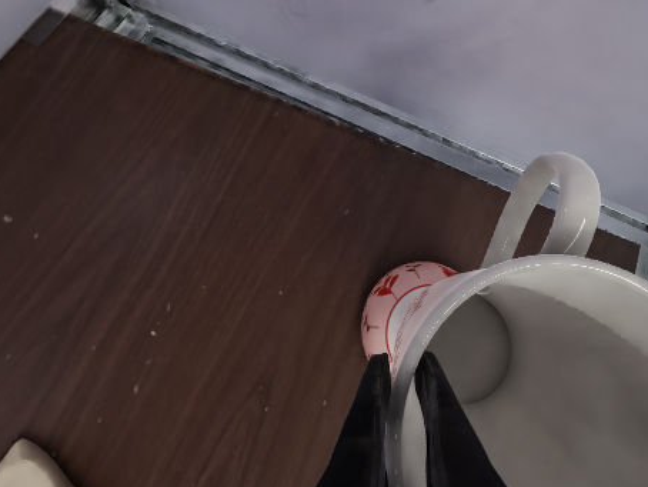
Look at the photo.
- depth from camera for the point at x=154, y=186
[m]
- 0.355 m.
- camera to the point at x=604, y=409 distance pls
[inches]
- 4.8 in.
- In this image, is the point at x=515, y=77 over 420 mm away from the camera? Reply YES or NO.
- NO.
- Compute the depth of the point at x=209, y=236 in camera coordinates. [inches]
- 13.4 in.
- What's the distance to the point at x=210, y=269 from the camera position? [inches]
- 13.3 in.
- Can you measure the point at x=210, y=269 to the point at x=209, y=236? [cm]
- 3.1 cm.
